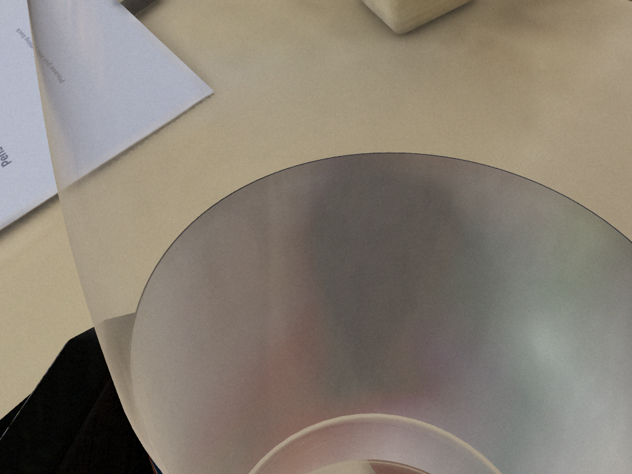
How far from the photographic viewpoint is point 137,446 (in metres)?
0.081

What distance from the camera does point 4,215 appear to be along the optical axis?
13.25 inches

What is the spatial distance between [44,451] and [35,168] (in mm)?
322

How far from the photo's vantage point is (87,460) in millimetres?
66

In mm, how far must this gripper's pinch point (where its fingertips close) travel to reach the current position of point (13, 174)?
307

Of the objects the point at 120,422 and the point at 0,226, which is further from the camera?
the point at 0,226

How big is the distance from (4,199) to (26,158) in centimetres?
2.8

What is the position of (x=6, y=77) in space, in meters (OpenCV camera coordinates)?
(-0.189, -0.097, 0.399)

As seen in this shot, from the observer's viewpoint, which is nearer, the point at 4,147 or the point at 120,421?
the point at 120,421

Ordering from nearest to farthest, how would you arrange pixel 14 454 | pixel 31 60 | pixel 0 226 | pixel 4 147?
pixel 14 454 → pixel 0 226 → pixel 4 147 → pixel 31 60

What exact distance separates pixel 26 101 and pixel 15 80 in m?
0.023

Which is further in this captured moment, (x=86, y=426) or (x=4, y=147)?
(x=4, y=147)

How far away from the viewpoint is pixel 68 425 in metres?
0.065

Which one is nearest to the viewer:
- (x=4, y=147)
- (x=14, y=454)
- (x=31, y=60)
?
(x=14, y=454)

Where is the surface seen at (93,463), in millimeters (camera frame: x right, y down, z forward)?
(-23, 23, 68)

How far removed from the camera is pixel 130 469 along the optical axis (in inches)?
3.10

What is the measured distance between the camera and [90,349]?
0.076 meters

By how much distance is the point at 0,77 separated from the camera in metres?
0.400

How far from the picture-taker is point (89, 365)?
0.241 ft

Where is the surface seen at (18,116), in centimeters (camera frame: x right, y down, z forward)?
(-17.1, -7.0, 37.7)

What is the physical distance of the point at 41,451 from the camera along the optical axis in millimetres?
62

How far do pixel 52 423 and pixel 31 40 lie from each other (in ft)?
1.350

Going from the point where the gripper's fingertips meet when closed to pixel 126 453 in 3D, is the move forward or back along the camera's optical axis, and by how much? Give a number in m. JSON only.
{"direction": "back", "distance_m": 0.028}

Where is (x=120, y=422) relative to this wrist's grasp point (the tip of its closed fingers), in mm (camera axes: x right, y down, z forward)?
(-37, 12, -30)
